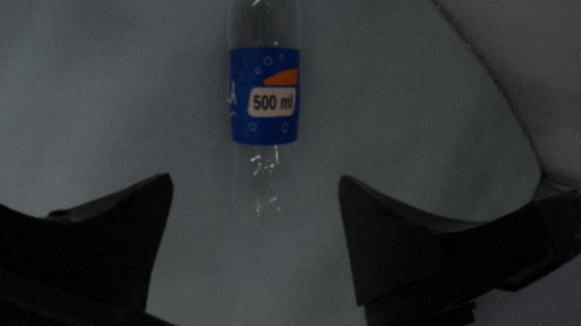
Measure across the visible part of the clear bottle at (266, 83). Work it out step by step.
True size ≈ 5.6 cm
Edges: (228, 83), (301, 83)
Apparent size = 301 − 228 = 73 px
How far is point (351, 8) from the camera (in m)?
0.27
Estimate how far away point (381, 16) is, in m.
0.28
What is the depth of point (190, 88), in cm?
25.0
